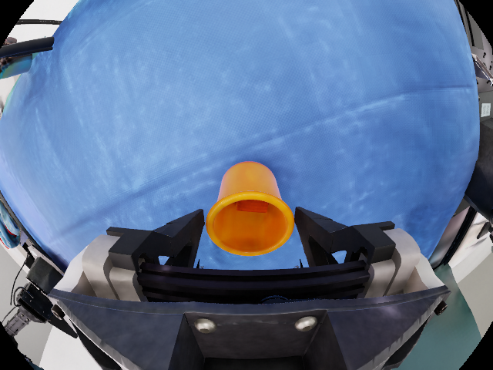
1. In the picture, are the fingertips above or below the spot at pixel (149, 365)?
above
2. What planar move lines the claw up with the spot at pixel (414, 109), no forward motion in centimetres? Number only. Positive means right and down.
(16.4, -10.0)
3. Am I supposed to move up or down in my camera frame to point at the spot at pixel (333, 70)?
up
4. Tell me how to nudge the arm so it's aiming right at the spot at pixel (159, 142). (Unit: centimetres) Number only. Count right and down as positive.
(-8.0, -5.6)
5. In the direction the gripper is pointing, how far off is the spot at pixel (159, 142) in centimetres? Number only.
3.4
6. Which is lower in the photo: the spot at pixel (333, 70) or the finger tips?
the finger tips
